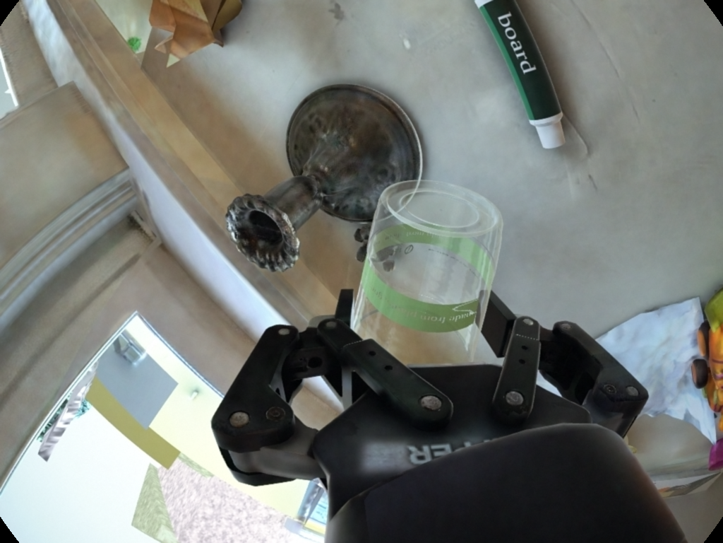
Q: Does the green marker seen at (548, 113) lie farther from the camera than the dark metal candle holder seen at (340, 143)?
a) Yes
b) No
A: b
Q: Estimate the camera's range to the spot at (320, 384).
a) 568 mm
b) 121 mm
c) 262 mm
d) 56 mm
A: c
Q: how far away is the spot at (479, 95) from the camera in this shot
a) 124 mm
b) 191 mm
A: a
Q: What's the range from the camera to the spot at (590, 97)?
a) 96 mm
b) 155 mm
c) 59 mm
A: a
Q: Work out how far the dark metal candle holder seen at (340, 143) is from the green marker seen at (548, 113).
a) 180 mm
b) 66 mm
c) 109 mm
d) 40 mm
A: c
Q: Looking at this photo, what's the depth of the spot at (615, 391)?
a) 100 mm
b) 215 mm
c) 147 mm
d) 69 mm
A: d
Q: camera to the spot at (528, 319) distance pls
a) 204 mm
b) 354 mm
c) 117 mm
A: c
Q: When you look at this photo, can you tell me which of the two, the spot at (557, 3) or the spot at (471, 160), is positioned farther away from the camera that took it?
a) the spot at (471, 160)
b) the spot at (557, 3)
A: a
